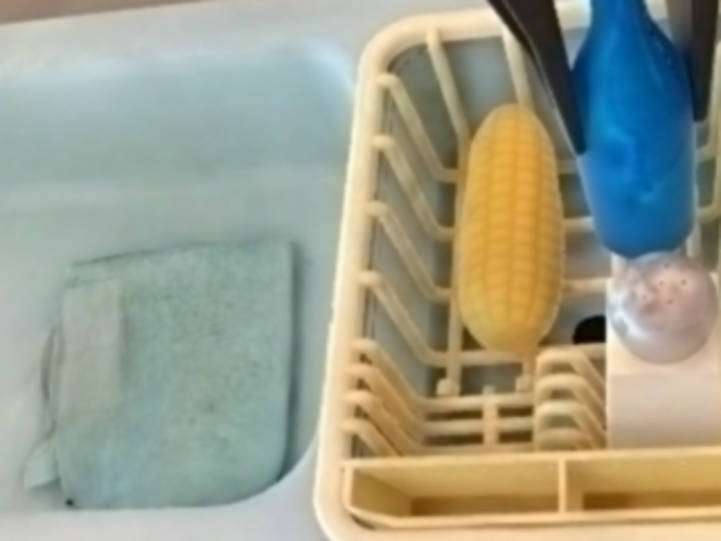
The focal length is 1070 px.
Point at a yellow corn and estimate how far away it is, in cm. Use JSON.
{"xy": [528, 269], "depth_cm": 32.0}
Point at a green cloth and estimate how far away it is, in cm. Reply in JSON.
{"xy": [201, 350], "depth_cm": 36.3}
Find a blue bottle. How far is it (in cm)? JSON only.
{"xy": [627, 190], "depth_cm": 28.5}
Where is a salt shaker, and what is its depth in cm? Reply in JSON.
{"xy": [643, 397], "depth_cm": 26.4}
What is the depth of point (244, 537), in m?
0.280
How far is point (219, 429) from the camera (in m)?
0.346
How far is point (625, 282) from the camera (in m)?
0.246
